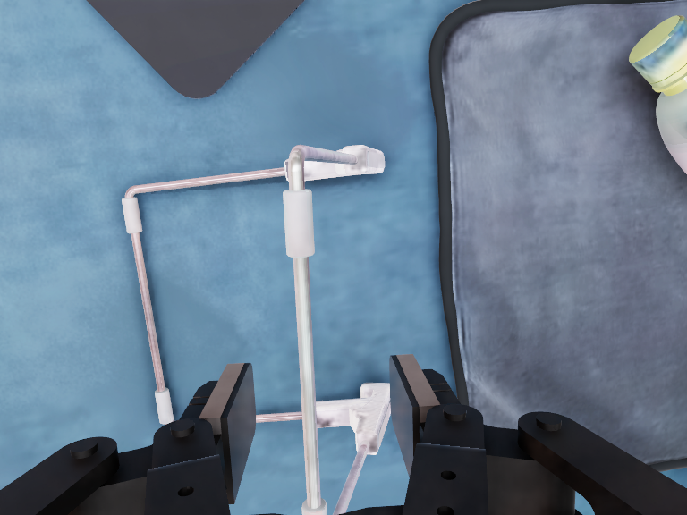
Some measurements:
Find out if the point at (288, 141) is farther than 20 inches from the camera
No.
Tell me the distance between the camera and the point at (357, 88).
I'd say 11.8 inches.
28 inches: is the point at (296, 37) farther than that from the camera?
No.
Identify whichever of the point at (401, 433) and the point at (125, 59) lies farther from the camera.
It's the point at (125, 59).
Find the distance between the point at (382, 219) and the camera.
I'd say 12.3 inches.
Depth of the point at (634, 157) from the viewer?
12.2 inches or so.
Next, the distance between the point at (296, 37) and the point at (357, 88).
Roughly 1.7 inches in a straight line.
